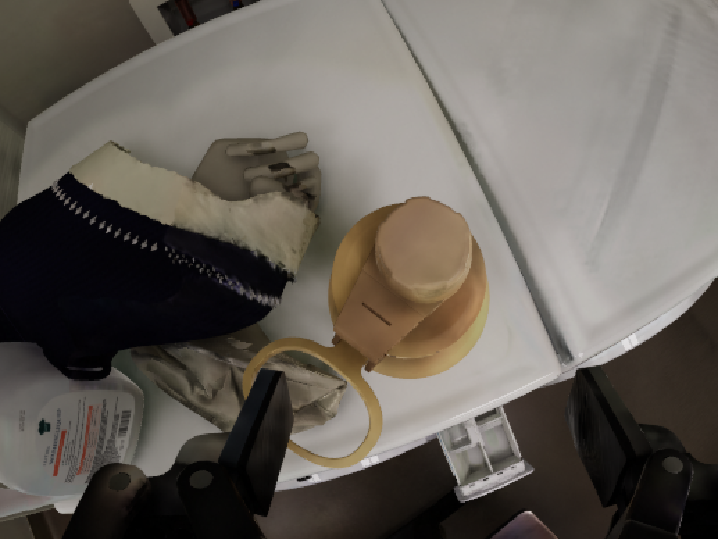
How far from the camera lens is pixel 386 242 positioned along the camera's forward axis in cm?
15.8

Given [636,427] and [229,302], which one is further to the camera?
[229,302]

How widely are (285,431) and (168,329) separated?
0.860 ft

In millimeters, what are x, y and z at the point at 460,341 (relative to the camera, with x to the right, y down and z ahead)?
(50, 37, 199)

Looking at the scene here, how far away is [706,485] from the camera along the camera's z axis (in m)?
0.059

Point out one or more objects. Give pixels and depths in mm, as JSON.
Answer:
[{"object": "navy knit garment", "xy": [168, 243], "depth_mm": 331}, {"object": "translucent white detergent jug", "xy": [20, 413], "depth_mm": 239}]

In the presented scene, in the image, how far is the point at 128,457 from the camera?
39.2cm

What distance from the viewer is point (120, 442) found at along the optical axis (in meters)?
0.372

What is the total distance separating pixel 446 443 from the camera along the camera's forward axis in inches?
25.14

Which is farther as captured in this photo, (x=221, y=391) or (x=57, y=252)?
(x=221, y=391)

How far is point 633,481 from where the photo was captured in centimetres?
6.8

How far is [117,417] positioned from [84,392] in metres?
0.060

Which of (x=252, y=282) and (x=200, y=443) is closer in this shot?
(x=200, y=443)

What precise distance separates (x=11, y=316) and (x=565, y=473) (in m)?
1.680

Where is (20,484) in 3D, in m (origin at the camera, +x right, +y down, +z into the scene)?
(-0.299, 0.190, 0.237)

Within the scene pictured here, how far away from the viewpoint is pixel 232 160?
421mm

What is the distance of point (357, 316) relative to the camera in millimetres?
172

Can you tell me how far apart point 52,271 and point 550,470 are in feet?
5.306
